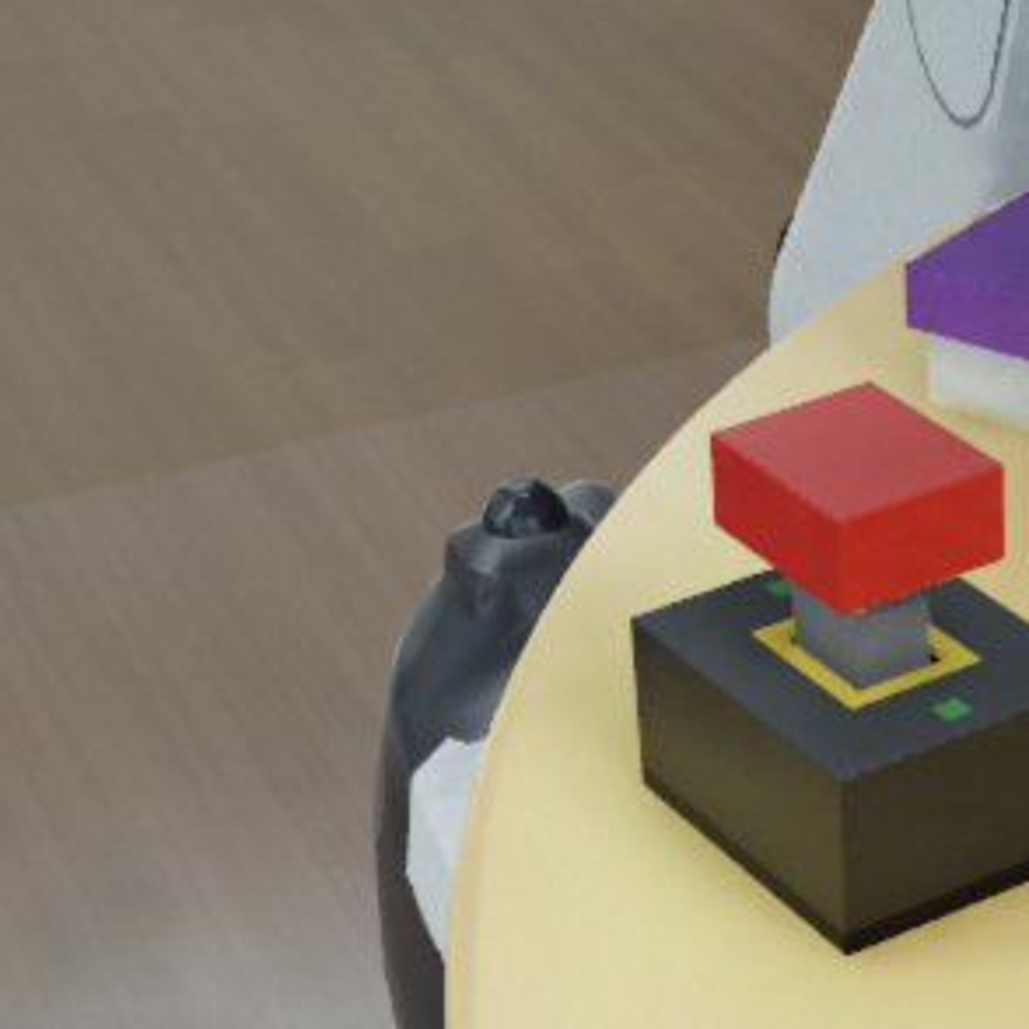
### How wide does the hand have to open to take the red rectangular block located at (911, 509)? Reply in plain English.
roughly 55 mm

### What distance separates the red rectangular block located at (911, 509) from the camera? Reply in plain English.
That's 667 mm.

